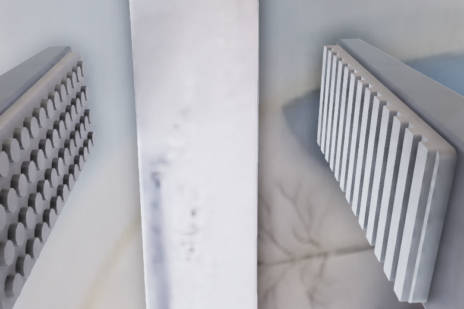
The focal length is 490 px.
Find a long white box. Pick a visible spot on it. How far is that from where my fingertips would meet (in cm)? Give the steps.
Where the fingertips would meet: pixel (206, 96), depth ≈ 10.6 cm
Long white box: pixel (198, 47), depth ≈ 10.1 cm
Ahead = object depth - fingertip depth = 10.1 - 10.6 = -0.5 cm
Right of the fingertips ≈ -0.2 cm
Down from the fingertips ≈ -1.0 cm
Straight-line distance = √(ahead² + right² + down²) = √((-0.5)² + (-0.2)² + (-1.0)²) = 1.1 cm
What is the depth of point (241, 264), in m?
0.113
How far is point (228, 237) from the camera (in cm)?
11.2
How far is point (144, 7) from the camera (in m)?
0.100
